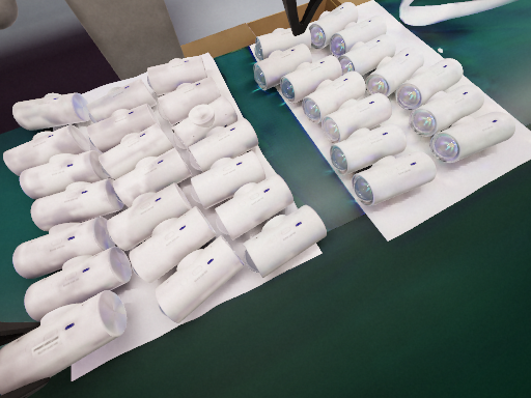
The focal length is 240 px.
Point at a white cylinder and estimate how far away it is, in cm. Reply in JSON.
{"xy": [12, 370], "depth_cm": 21.0}
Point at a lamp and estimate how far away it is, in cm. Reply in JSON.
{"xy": [488, 124], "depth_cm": 33.7}
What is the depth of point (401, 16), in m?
0.513
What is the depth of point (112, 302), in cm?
25.4
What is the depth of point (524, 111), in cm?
40.3
